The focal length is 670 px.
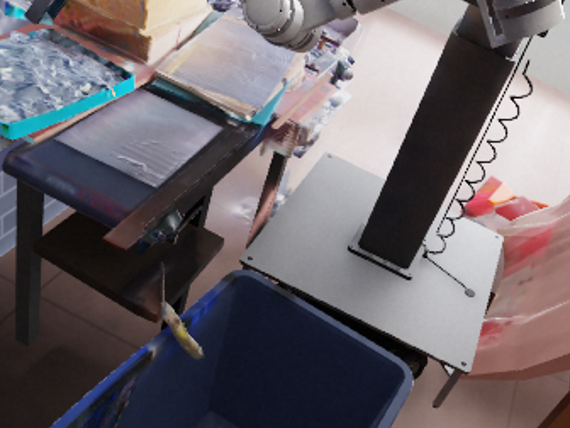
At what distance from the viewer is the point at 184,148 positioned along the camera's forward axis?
1.272 metres

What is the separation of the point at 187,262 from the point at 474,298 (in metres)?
0.726

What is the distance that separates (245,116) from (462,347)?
0.696m

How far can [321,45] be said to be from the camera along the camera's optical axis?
1763mm

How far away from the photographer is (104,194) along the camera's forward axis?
1.125m

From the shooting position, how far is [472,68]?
4.244 feet

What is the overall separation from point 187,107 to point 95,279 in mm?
394

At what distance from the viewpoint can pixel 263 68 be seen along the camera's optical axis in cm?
146.0

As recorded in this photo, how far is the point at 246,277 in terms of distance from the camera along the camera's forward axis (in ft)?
4.153

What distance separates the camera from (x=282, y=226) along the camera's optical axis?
64.19 inches

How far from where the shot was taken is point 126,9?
1.378 meters

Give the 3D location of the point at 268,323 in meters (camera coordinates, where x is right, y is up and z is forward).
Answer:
(-0.028, -0.212, 1.291)

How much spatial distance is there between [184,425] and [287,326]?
1.079ft

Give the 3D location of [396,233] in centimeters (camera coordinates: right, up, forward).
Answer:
(26.6, -4.7, 156.1)

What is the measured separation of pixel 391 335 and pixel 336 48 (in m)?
0.794

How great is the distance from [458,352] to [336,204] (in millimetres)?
518

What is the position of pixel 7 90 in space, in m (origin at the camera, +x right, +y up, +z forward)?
(-0.449, 0.200, 1.167)

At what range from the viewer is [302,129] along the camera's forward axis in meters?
1.937
